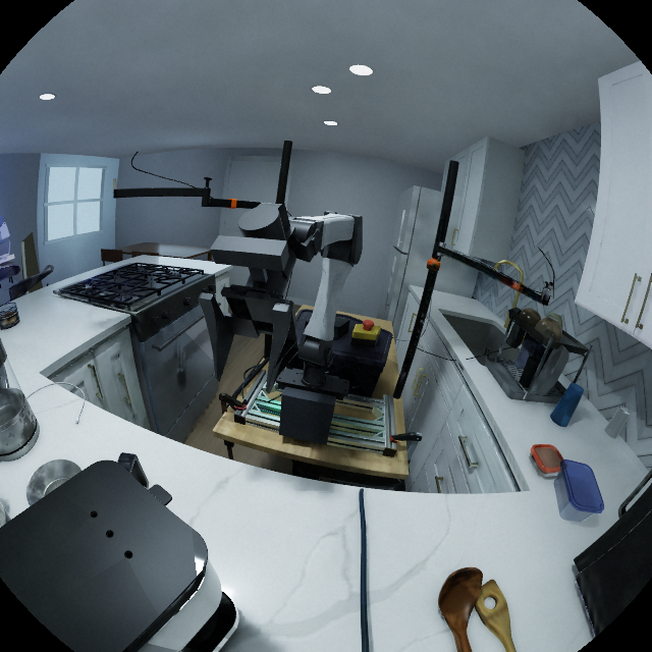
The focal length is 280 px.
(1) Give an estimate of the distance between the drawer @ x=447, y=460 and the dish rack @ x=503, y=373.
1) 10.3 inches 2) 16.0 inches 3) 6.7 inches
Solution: 2
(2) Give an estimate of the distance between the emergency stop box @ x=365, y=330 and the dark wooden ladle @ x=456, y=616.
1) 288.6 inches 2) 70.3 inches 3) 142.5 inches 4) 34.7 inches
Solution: 4
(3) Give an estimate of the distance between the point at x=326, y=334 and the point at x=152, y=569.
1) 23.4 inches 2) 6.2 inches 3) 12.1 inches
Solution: 1
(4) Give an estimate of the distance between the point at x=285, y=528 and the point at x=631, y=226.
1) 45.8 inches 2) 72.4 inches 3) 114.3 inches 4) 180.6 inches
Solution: 1
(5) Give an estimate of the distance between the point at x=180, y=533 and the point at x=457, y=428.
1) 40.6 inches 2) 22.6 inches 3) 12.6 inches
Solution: 1
